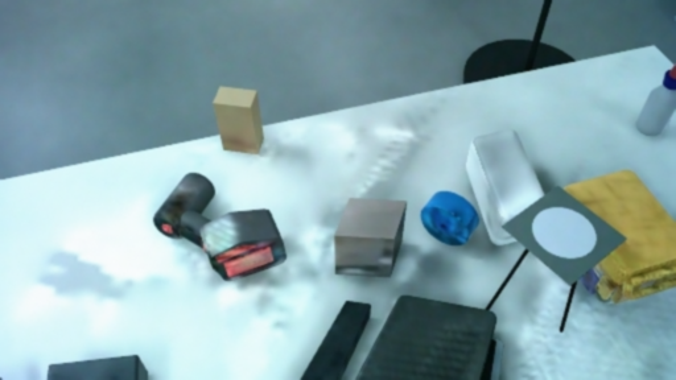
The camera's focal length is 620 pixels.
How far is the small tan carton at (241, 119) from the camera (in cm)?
97.8
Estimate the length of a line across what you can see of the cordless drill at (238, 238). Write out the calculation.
Real size: about 19.3 cm
Opposite edges: (173, 190), (275, 266)
Size in the image = sqrt((275 - 173)^2 + (266 - 190)^2) = 127 px
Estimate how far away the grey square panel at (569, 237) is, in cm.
77.3
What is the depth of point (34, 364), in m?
0.818
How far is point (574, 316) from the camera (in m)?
0.856
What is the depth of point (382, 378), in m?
0.758
